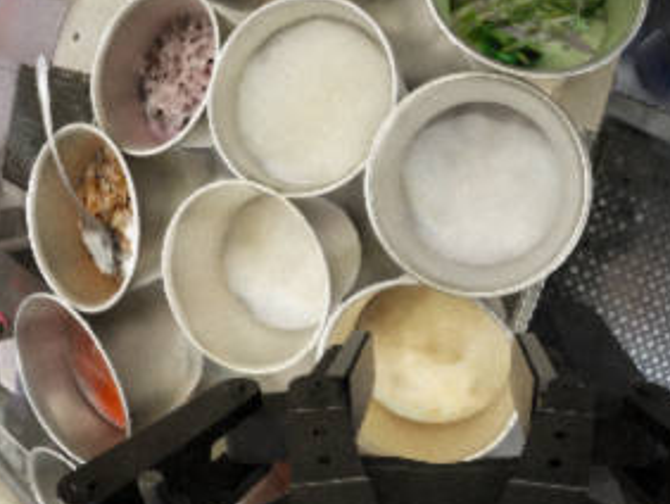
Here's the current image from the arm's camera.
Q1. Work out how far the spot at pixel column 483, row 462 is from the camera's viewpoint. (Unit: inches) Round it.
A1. 3 in

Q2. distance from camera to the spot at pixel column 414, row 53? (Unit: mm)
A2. 338 mm

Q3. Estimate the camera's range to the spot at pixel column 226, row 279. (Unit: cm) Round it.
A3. 36 cm

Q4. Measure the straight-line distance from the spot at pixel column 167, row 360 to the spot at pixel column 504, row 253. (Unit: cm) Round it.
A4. 30 cm

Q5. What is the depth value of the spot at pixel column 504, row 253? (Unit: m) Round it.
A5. 0.27 m

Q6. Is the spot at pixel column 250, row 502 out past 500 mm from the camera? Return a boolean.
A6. false

